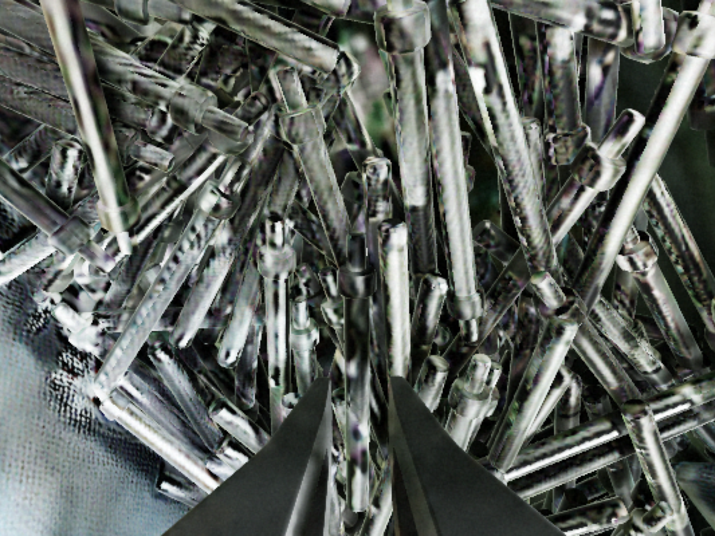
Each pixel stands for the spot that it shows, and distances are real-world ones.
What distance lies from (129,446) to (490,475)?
11.9cm

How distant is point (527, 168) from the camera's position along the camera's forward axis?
0.304 feet

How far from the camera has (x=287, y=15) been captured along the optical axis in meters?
0.11

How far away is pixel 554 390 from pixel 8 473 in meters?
0.12

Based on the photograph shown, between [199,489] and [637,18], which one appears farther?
[199,489]

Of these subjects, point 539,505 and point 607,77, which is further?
point 539,505

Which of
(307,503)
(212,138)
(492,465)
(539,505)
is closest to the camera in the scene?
(307,503)

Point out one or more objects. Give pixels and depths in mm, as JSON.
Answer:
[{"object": "grey metal rod", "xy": [201, 107], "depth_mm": 96}]

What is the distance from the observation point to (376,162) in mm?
103

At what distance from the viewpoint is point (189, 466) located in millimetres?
155

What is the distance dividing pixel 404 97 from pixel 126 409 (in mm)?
118

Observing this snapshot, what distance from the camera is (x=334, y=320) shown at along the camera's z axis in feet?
0.40

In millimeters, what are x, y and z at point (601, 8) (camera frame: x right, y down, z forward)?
(39, -42, 83)

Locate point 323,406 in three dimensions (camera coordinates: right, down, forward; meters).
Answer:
(-0.006, 0.025, 0.094)

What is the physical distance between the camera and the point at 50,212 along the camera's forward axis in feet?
0.36

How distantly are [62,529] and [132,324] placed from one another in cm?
4.8

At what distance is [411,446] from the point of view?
7.7 centimetres

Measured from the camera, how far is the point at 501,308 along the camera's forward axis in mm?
119
